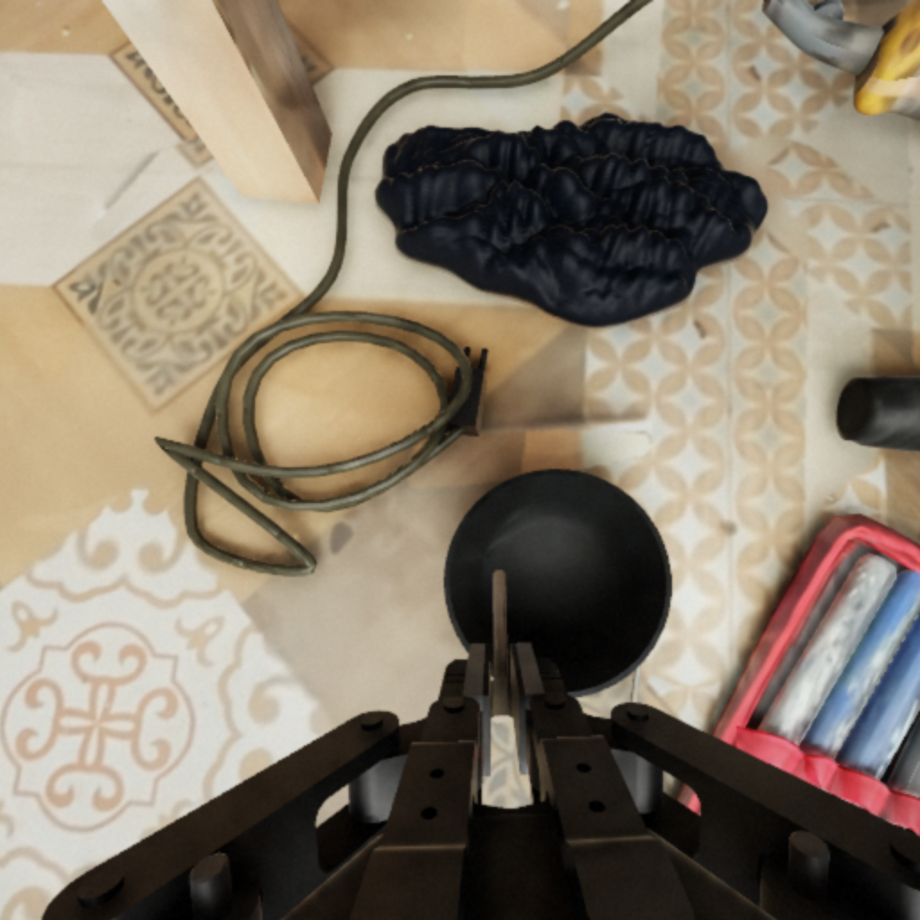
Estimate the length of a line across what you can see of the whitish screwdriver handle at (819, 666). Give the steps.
Actual size ≈ 10.1 cm
Edge pixels: (779, 734), (883, 558)
Size in the image = √((883 - 779)² + (734 - 558)²) = 204 px
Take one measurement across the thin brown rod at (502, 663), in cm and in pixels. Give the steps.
Actual size ≈ 5.6 cm
Edge pixels: (502, 570), (502, 721)
Size in the image = 721 - 570 = 151 px
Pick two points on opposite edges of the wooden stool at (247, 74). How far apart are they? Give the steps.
Actual size ≈ 6.8 cm
Edge pixels: (186, 119), (294, 42)
Size in the image = √((294 - 186)² + (119 - 42)²) = 133 px
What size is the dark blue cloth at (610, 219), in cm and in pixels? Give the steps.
Actual size ≈ 21.5 cm
Edge pixels: (395, 237), (769, 207)
Size in the image = √((769 - 395)² + (237 - 207)²) = 375 px
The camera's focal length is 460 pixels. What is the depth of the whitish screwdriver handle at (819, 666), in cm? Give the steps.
Distance from the camera = focal length × actual size / size in the image = 460 × 10.1 / 204 = 22.8 cm
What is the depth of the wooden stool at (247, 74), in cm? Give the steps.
Distance from the camera = focal length × actual size / size in the image = 460 × 6.8 / 133 = 23.5 cm
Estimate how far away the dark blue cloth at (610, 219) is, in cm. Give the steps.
Distance from the camera = focal length × actual size / size in the image = 460 × 21.5 / 375 = 26.4 cm
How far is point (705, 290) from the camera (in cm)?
27.3
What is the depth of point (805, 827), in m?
0.073
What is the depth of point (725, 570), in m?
0.249
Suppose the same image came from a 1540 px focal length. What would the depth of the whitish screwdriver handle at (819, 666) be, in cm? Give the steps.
Distance from the camera = focal length × actual size / size in the image = 1540 × 10.1 / 204 = 76.2 cm
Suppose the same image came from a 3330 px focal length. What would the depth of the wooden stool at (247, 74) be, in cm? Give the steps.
Distance from the camera = focal length × actual size / size in the image = 3330 × 6.8 / 133 = 170.3 cm
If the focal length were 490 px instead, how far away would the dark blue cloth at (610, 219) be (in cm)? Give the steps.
Distance from the camera = focal length × actual size / size in the image = 490 × 21.5 / 375 = 28.1 cm
